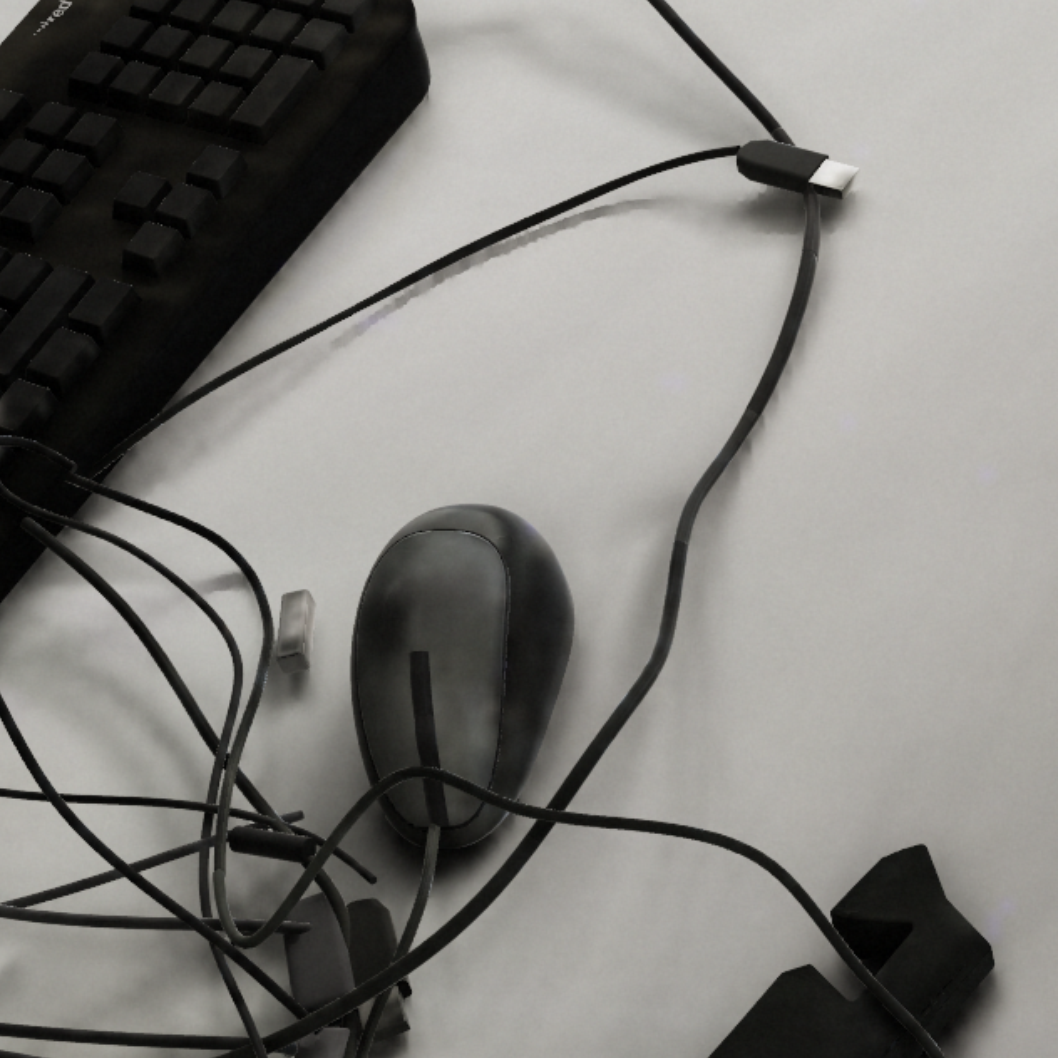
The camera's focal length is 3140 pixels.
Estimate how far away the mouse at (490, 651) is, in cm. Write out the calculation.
Actual span ≈ 6.3 cm
Opposite edges: (351, 637), (569, 659)
Apparent span = √((569 - 351)² + (659 - 637)²) = 219 px
Depth = focal length × actual span / apparent span = 3140 × 6.3 / 219 = 90.3 cm
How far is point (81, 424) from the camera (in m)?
1.010
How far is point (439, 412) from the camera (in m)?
1.002
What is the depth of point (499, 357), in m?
1.012
